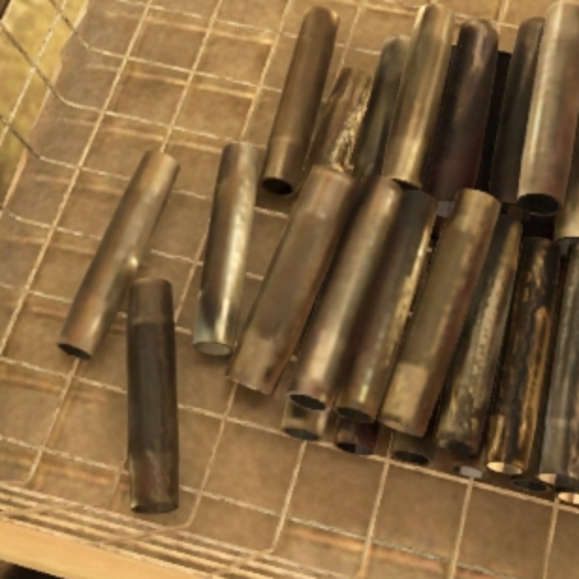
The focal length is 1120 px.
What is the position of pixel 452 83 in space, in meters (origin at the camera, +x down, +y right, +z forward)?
(-0.097, 0.076, 0.521)

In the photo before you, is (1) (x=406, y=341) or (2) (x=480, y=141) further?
(2) (x=480, y=141)

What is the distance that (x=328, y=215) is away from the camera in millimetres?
490

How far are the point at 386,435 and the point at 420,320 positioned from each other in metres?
0.065

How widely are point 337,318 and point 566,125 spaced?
0.439 feet

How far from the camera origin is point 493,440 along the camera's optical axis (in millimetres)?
458

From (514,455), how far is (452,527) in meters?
0.050

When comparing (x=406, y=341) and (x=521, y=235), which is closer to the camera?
(x=406, y=341)

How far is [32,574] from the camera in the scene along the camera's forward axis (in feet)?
1.740

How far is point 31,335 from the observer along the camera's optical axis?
541 millimetres

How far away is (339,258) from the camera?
48.4cm

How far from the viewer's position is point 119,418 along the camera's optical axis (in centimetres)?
51.9

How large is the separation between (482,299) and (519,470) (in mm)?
72

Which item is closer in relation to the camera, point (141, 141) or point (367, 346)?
point (367, 346)

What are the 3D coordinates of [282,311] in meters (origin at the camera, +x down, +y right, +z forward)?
(0.009, -0.003, 0.483)

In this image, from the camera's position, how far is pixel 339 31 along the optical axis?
0.591 metres

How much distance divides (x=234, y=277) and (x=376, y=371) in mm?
84

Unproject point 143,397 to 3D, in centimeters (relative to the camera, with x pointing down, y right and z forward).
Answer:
(4.6, -6.2, 48.2)

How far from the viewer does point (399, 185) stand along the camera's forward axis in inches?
20.40

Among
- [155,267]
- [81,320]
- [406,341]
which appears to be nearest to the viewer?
[406,341]

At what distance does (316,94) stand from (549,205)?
12.8cm

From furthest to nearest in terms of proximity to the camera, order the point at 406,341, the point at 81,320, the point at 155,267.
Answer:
the point at 155,267 > the point at 81,320 > the point at 406,341

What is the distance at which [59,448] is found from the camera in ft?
1.698
